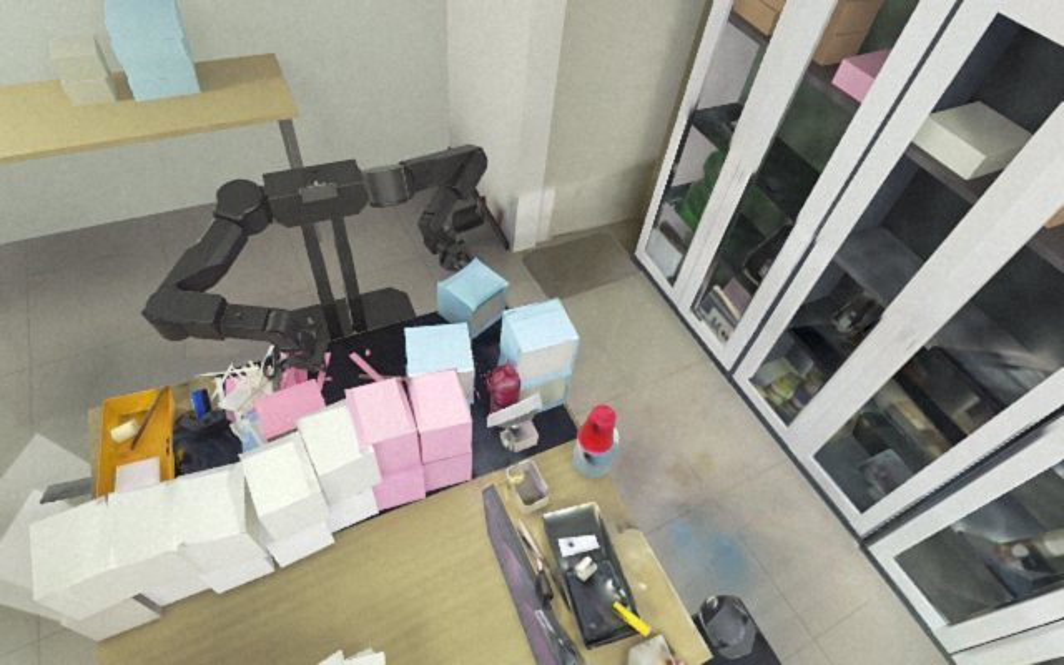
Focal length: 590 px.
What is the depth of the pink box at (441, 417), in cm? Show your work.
Physical size: about 21.6 cm
Opposite edges: (431, 372), (450, 457)
Size in the image = sqrt((450 - 431)^2 + (457 - 372)^2) = 87 px
Distance from the camera = focal length * physical size / size in the image = 590 * 21.6 / 87 = 146.5 cm
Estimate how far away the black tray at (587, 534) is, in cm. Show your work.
Physical size: about 14.8 cm
Opposite edges: (562, 584), (619, 564)
Size in the image = sqrt((619 - 562)^2 + (584 - 564)^2) = 60 px
Distance from the camera = focal length * physical size / size in the image = 590 * 14.8 / 60 = 145.5 cm
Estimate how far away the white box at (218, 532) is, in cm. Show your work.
Physical size: about 21.2 cm
Opposite edges: (202, 470), (228, 566)
Size in the image = sqrt((228 - 202)^2 + (566 - 470)^2) = 99 px
Distance from the camera = focal length * physical size / size in the image = 590 * 21.2 / 99 = 126.3 cm
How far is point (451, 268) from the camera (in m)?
1.98
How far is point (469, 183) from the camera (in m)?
2.00
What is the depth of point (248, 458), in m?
1.25
